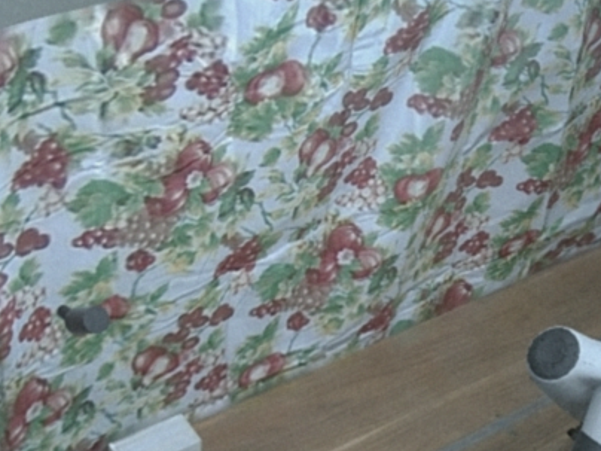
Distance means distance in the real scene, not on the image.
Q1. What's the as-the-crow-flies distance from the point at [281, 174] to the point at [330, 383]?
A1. 0.51 m.

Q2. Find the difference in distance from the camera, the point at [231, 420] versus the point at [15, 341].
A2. 0.41 m.

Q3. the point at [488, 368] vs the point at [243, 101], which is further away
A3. The point at [488, 368].

